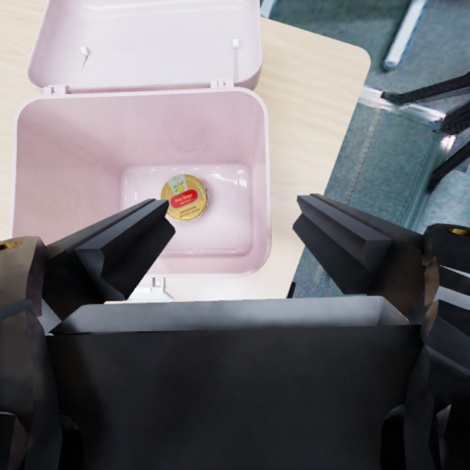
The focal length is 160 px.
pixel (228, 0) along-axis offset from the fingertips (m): 0.176
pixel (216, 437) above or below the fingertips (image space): below
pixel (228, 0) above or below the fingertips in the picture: above
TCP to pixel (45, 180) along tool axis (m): 0.059
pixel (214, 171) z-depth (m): 0.254
